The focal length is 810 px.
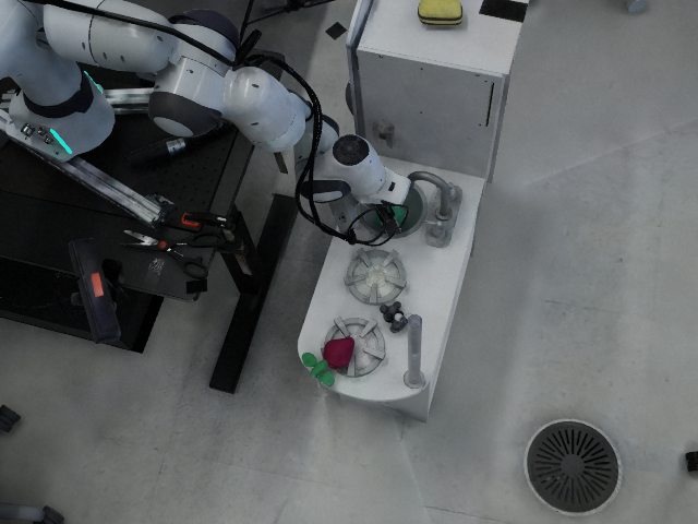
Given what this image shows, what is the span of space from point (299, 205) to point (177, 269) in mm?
272

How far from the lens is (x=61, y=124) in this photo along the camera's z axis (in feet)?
5.051

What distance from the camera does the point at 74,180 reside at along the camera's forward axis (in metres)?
1.654

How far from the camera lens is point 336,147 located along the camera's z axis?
5.180 ft

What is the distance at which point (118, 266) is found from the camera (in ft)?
5.120

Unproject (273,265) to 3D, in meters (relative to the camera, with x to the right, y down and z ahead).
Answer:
(-0.216, 0.011, 2.295)

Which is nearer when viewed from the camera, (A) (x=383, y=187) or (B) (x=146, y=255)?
(B) (x=146, y=255)

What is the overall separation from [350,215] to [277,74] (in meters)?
0.345

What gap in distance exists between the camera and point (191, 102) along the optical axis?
129.2cm

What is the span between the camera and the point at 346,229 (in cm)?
171.7

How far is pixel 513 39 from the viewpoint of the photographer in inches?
62.19

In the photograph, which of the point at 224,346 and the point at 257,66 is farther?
the point at 224,346

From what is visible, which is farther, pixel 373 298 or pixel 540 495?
pixel 540 495

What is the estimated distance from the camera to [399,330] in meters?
1.735

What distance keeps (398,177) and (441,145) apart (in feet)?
0.608

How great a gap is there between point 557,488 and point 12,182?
1.460 meters

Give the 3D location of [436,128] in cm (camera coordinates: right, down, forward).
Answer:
(19.2, -29.2, 176.3)
